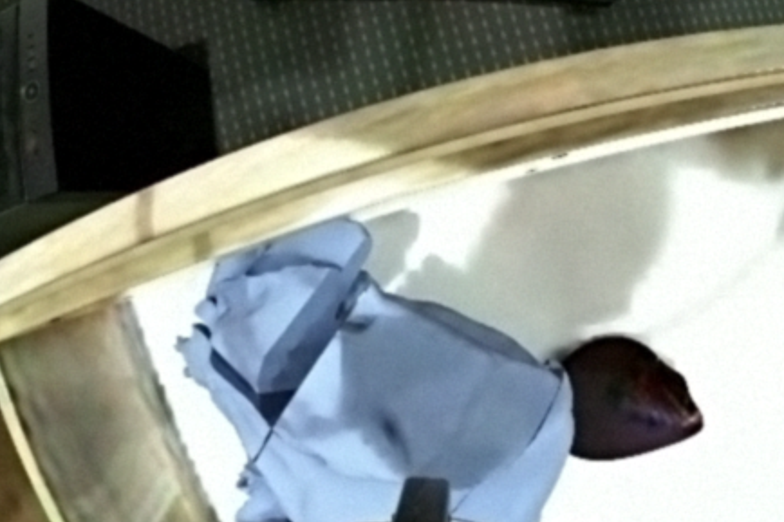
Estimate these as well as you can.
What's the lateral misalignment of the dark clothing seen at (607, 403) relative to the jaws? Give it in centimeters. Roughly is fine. 10 cm to the right
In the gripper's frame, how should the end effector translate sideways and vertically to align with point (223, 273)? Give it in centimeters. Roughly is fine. 11 cm to the left / 7 cm up
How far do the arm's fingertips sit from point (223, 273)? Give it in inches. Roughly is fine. 7 in
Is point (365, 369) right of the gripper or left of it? left
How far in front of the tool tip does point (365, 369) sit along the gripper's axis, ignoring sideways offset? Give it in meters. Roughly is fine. 0.08 m
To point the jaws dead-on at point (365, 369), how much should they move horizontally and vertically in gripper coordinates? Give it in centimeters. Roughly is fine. 3 cm to the left / 3 cm up
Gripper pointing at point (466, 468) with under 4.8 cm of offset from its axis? yes
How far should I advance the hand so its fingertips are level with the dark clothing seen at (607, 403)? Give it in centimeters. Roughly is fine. 19 cm
